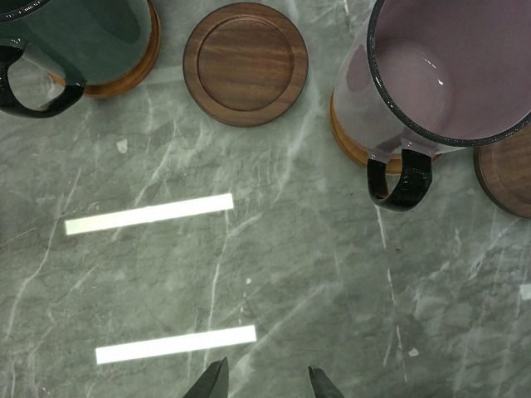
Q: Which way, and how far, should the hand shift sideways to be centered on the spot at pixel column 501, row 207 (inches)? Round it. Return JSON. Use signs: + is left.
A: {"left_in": -7}
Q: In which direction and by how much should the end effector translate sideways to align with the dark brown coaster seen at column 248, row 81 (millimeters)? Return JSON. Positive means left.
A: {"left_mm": 11}
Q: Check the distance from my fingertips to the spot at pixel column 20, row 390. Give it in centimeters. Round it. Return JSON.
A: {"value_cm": 23}
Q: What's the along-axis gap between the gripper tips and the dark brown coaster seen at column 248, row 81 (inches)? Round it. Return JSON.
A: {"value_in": 7}
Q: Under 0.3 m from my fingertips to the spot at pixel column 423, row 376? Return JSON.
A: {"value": true}
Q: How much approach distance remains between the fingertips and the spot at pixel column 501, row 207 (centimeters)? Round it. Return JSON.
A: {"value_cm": 13}
